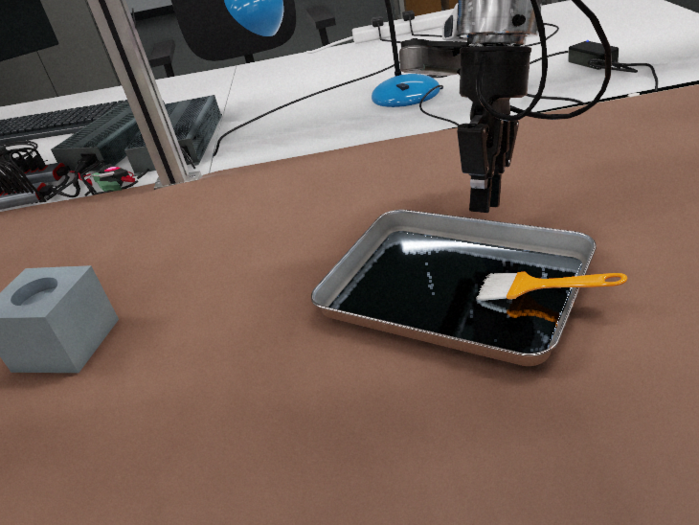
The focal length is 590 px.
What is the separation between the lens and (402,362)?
57.7 centimetres

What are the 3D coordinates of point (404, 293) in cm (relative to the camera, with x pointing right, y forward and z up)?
(6.2, 66.2, -3.5)

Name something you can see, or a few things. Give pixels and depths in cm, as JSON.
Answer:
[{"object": "metal tray", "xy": [366, 287], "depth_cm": 68.3}, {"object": "brush", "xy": [510, 287], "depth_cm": 61.7}]

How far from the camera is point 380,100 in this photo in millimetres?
1166

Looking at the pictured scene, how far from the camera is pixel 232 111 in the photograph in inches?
51.44

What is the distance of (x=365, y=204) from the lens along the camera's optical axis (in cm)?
85.1

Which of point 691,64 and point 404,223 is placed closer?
point 404,223

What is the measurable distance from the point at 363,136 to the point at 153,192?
376 mm

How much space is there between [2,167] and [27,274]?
455mm

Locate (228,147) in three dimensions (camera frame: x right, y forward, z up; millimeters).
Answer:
(-231, 1136, 220)

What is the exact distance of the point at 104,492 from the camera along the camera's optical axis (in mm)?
513

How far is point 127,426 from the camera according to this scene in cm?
57.3

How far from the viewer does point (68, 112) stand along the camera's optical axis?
145.0 centimetres

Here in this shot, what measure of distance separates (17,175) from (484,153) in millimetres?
829

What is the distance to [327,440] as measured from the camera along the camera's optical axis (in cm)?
51.6

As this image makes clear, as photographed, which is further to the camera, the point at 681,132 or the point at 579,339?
the point at 681,132

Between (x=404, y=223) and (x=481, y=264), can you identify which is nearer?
(x=481, y=264)

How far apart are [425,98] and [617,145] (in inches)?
15.76
